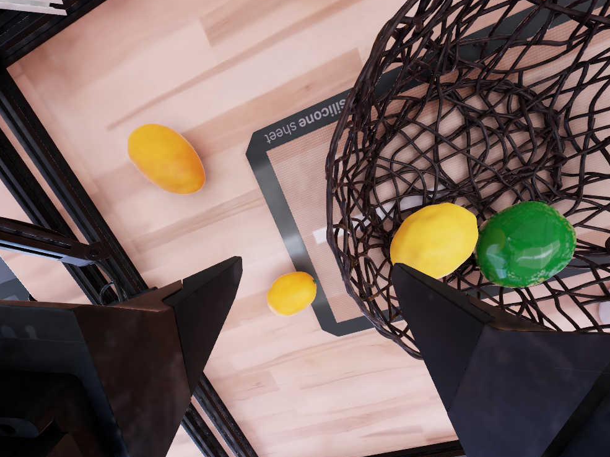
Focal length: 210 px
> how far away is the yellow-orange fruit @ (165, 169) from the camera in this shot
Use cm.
20.4 centimeters
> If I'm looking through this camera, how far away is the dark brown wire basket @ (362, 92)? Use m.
0.128 meters
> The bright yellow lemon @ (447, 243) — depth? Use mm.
188 millimeters
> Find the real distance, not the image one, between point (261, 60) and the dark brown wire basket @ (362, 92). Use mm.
158 millimeters
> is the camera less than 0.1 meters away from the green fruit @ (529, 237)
No
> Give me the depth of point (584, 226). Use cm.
21.3 centimeters
